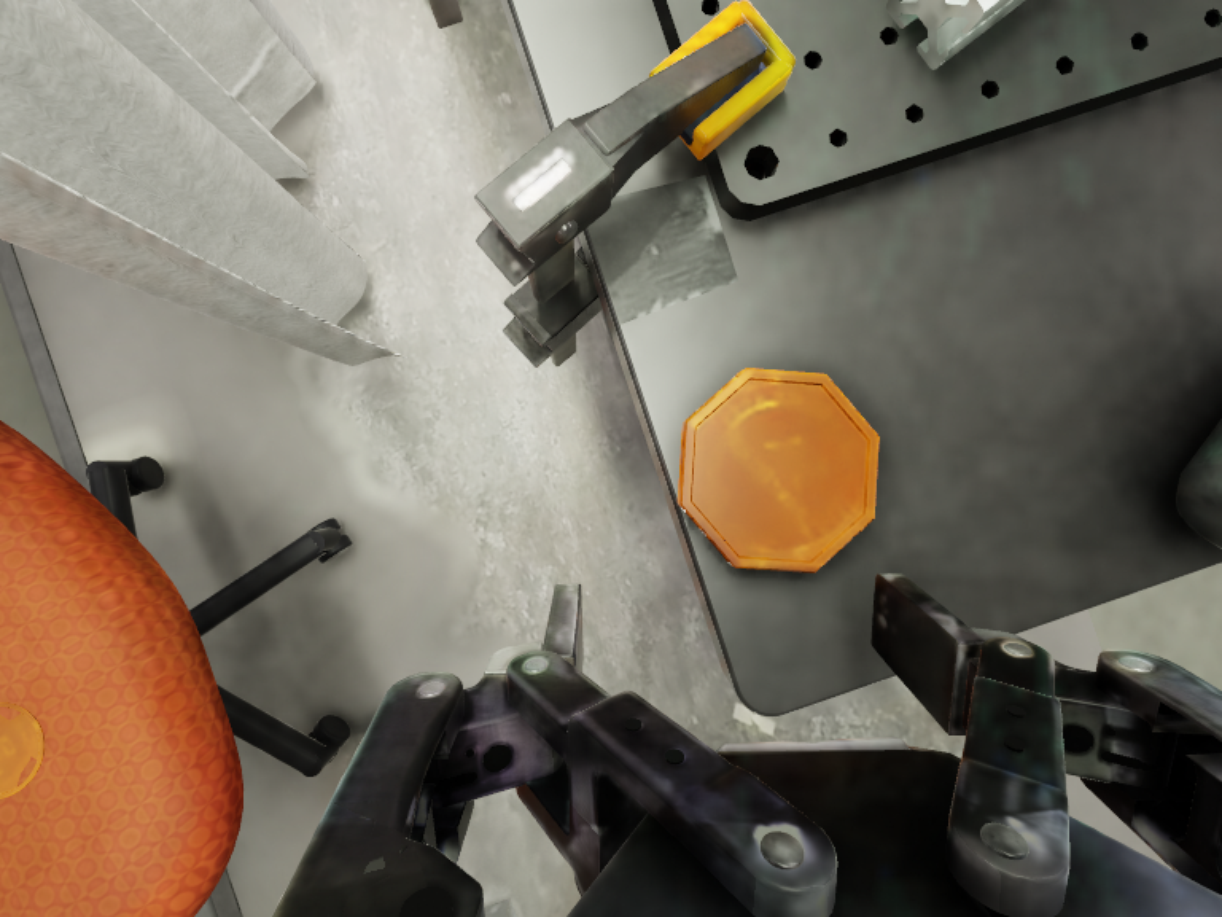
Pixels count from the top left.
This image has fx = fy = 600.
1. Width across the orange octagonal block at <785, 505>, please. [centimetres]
6.3 centimetres
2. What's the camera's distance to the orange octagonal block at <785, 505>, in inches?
7.6 inches
